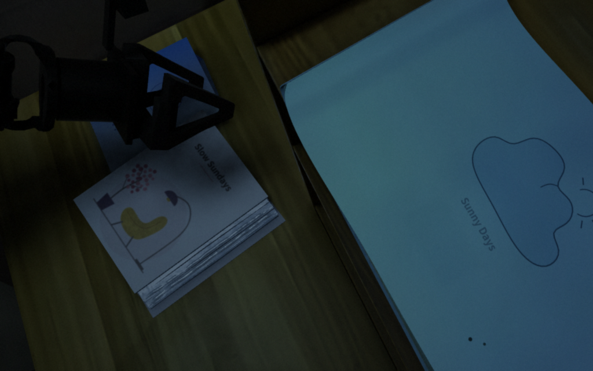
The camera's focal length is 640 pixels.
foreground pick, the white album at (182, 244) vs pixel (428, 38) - pixel (428, 38)
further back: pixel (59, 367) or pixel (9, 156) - pixel (9, 156)
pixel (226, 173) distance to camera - 735mm
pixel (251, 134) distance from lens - 780mm
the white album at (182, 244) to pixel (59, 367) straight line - 189mm
